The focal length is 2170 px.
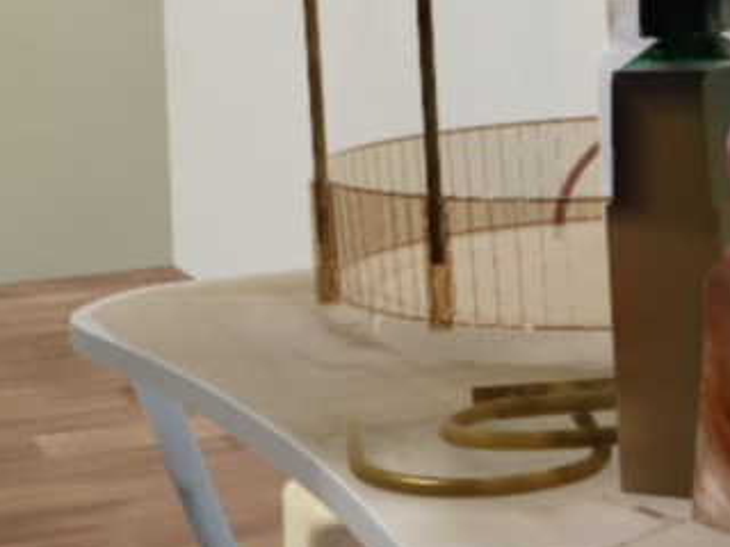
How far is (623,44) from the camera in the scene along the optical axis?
84.3 cm

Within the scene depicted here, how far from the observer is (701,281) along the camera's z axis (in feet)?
1.801

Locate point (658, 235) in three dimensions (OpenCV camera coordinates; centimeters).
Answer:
(7.5, -1.0, 55.3)

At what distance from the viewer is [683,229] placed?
0.549 m

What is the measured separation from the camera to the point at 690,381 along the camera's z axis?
55.5 cm

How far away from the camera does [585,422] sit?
2.060 feet

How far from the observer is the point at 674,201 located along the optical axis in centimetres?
54.9

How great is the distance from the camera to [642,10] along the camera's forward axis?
752 millimetres

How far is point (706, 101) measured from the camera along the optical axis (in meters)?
0.542

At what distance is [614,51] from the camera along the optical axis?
842 millimetres
